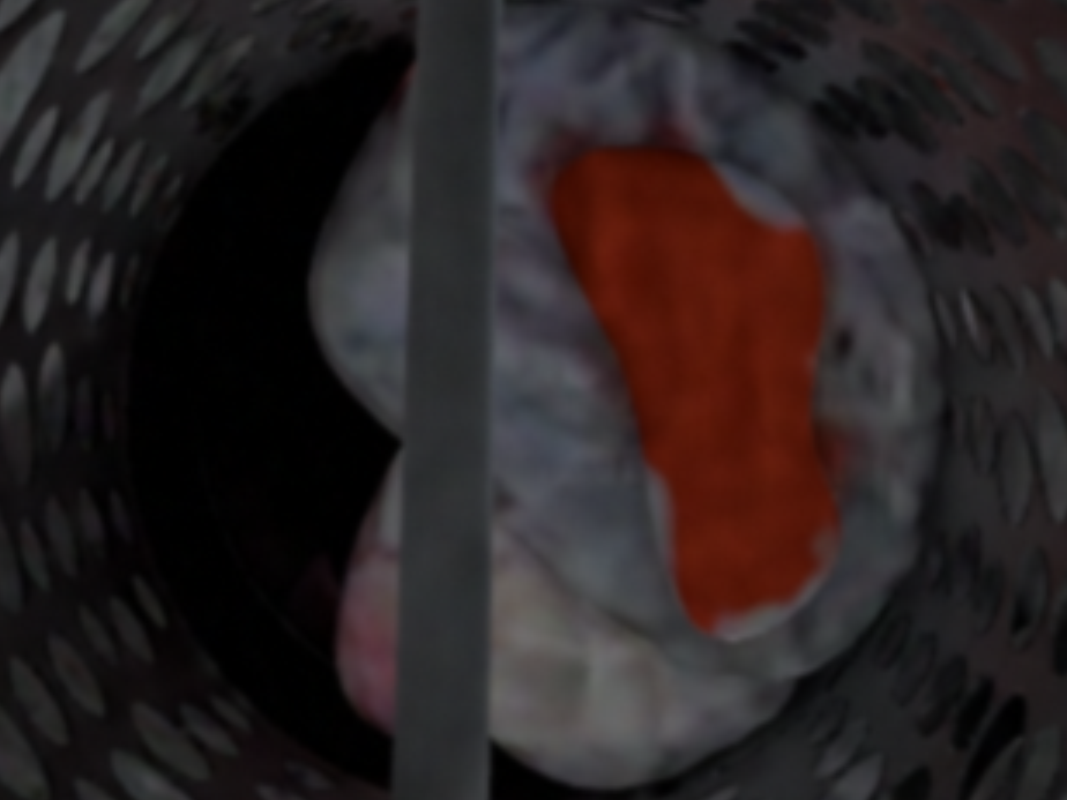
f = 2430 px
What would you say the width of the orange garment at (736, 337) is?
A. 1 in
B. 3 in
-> B
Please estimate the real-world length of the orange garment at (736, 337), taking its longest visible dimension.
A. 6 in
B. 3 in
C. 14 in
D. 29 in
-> A
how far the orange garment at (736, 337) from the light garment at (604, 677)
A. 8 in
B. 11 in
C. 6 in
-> C
